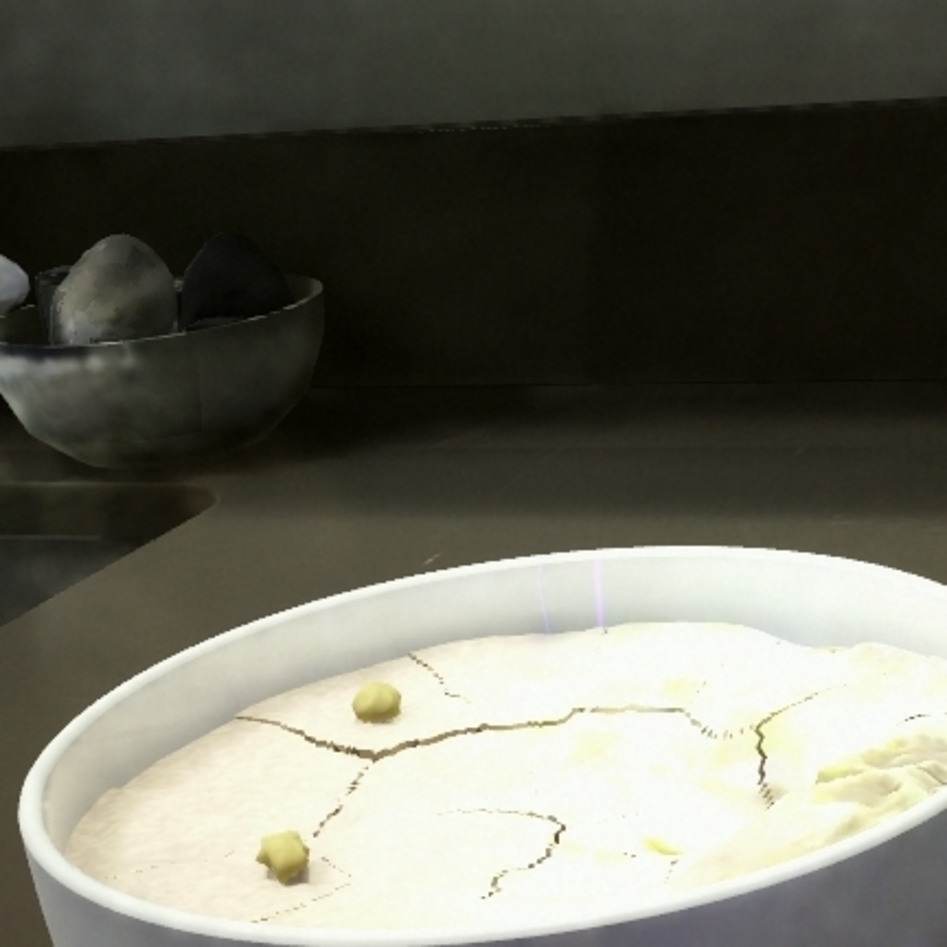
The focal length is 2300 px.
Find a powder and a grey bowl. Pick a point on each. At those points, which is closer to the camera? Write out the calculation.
Powder: at (733, 801), depth ≈ 39.9 cm
Grey bowl: at (191, 373), depth ≈ 80.9 cm
Depths: 39.9 < 80.9
Answer: powder
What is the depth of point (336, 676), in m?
0.444
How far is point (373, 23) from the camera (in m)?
0.909
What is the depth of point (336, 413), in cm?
89.7
